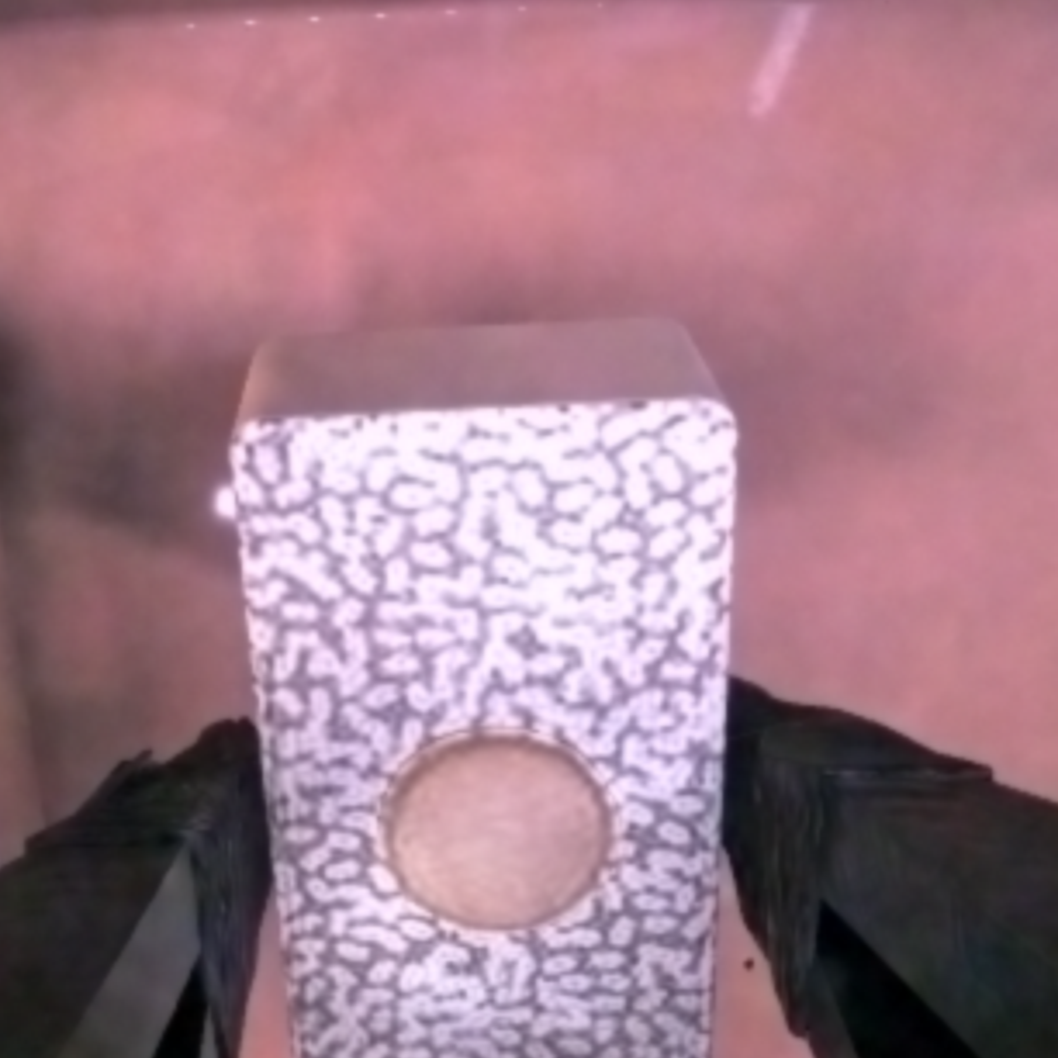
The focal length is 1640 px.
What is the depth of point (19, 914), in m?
0.10
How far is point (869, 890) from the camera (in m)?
0.11
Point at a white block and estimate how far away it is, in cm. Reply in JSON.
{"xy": [509, 793], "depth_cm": 12.9}
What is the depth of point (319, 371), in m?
0.12
